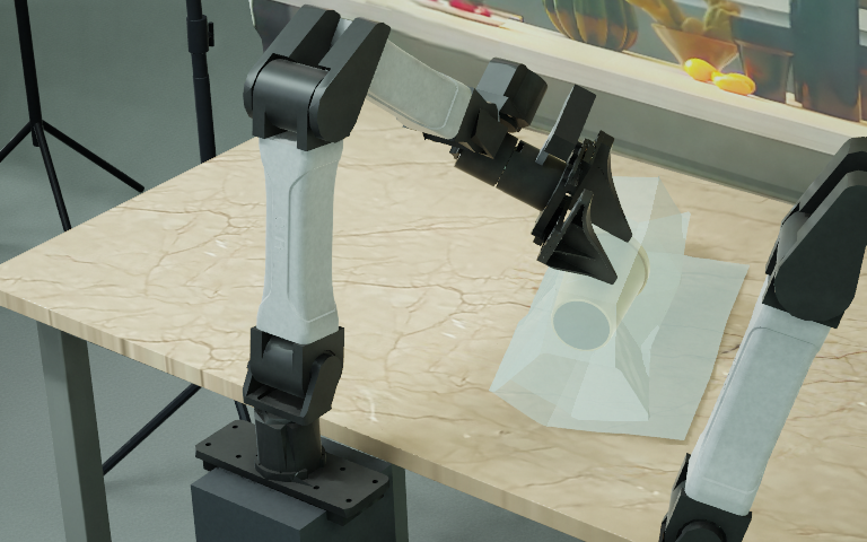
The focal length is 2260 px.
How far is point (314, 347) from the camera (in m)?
2.13
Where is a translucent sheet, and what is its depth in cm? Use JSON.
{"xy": [655, 317], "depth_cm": 239.6}
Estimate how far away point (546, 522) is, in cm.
215.1
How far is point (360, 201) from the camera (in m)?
2.75
